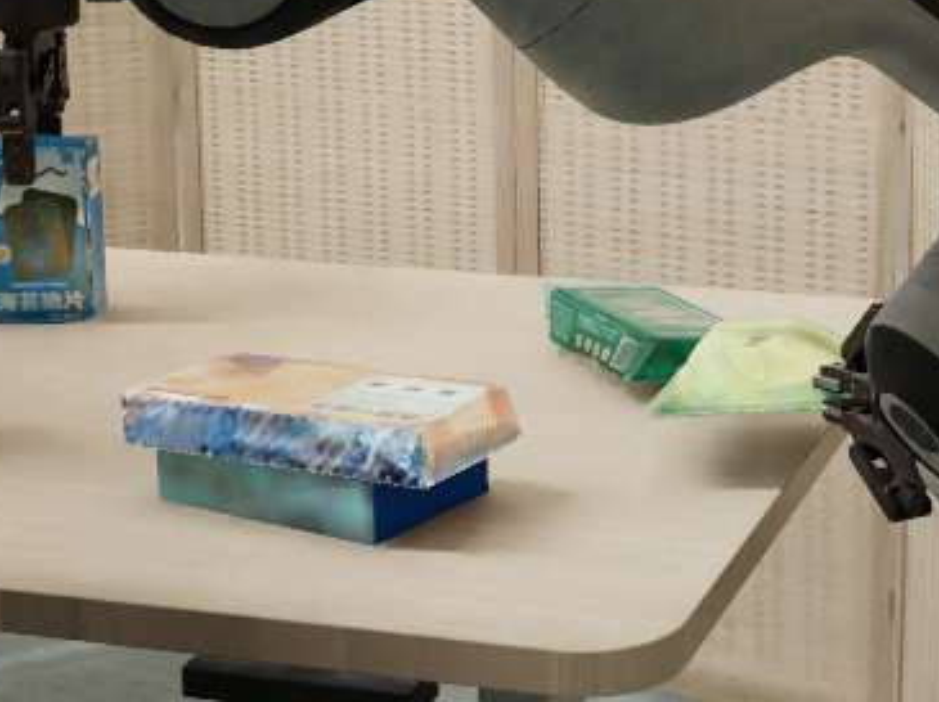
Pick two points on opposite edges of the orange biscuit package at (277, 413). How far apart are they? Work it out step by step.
True span ≈ 23.2 cm
Edge pixels: (121, 394), (511, 442)
Apparent span = sqrt((511 - 121)^2 + (442 - 394)^2) = 393 px
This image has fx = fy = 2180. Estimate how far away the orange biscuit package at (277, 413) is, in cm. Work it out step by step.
Depth = focal length * true span / apparent span = 2180 * 23.2 / 393 = 128.7 cm
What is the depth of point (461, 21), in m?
2.63
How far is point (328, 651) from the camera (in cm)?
110.2
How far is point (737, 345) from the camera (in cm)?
134.1
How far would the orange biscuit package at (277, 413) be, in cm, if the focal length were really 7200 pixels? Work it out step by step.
Depth = focal length * true span / apparent span = 7200 * 23.2 / 393 = 425.0 cm
